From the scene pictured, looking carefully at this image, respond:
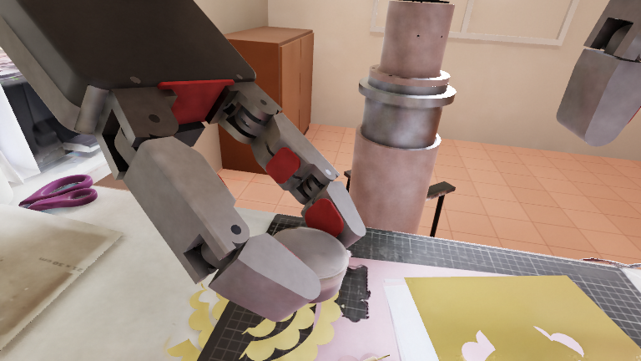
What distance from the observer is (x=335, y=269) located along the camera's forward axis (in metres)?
0.210

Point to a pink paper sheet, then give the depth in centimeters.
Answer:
(373, 331), 31.5 centimeters

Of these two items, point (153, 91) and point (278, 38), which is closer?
point (153, 91)

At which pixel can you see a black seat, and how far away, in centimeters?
[445, 186], 124.9 centimeters

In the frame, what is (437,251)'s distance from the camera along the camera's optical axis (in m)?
0.425

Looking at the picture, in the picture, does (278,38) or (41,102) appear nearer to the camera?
(41,102)

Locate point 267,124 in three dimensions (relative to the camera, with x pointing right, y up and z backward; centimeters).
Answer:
(-4.3, 4.6, -26.5)

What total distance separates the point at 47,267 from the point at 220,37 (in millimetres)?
311

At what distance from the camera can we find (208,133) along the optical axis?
1.990 m

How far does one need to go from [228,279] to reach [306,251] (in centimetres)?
6.4

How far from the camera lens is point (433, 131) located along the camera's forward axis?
55.5 centimetres

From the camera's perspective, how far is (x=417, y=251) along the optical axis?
421 millimetres

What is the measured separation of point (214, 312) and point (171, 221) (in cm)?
19.4

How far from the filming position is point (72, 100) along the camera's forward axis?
0.172 meters

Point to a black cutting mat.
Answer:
(617, 295)

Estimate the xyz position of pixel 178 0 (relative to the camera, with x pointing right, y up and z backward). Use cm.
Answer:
(-11.9, 15.1, -27.1)

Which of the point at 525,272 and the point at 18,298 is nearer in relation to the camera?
the point at 18,298

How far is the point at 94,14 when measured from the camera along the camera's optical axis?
0.640ft

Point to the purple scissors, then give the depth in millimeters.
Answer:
(42, 200), 457 millimeters

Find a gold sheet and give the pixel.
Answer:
[488, 313]

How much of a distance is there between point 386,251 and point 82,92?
354 mm

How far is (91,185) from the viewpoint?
0.516 m
